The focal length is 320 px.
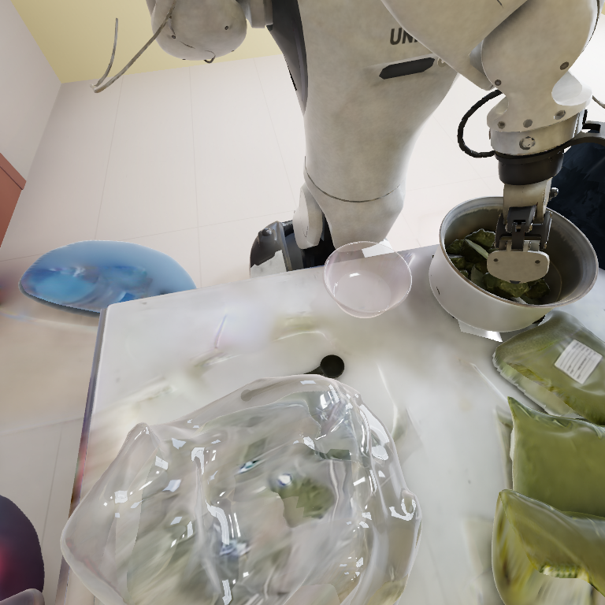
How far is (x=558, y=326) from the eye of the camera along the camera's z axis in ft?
1.686

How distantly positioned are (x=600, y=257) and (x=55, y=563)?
180.0 cm

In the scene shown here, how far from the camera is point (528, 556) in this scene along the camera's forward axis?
349 mm

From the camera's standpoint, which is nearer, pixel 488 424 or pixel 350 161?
pixel 488 424

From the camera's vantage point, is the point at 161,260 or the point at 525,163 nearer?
the point at 525,163

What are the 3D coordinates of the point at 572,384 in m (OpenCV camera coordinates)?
(0.396, 0.121, 0.468)

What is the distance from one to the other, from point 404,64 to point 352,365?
0.441 meters

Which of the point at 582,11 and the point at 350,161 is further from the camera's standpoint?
the point at 350,161

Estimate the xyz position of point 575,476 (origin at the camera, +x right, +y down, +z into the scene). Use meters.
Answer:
(0.351, 0.223, 0.410)

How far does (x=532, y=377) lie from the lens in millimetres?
496

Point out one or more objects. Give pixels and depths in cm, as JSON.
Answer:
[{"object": "large light-grey round container", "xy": [497, 313], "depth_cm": 51.3}, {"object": "round translucent plastic container", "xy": [383, 282], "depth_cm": 64.9}, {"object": "black measuring spoon", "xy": [332, 369], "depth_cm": 55.7}]

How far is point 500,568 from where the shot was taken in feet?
1.207

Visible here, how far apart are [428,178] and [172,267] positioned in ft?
5.424

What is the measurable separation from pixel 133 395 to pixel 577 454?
0.662m

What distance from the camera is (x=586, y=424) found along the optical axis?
0.431m

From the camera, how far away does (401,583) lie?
0.352 meters

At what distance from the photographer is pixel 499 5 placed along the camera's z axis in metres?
0.216

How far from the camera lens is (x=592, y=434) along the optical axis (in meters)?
0.422
